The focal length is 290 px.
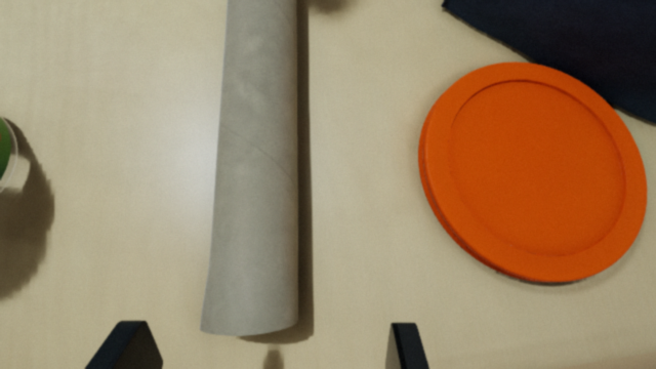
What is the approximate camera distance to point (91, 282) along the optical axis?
170mm

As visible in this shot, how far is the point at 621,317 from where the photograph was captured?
186 mm

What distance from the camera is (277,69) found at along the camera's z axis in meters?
0.16

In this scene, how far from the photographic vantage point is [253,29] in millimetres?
164

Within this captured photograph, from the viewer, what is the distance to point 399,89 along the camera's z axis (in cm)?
21.4

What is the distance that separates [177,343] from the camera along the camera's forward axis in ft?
0.54

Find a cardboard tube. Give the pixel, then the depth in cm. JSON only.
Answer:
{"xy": [240, 232], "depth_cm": 13.8}

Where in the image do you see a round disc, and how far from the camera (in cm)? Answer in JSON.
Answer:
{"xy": [510, 176], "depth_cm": 19.3}

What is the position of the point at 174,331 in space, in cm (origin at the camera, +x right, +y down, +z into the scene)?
(-8.9, 8.6, 16.7)

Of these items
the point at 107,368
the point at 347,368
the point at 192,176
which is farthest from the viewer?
the point at 192,176

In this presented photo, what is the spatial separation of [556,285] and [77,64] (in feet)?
1.18

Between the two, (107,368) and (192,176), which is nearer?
(107,368)

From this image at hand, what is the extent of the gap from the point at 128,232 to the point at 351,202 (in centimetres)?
14.1

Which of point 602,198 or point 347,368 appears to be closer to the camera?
point 347,368

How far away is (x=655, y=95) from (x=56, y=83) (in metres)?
0.42

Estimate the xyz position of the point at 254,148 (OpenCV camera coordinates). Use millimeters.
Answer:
(-38, -19, 148)

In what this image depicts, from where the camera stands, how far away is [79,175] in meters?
0.18

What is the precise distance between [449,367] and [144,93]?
268 millimetres

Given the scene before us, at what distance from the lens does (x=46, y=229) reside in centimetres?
17.5
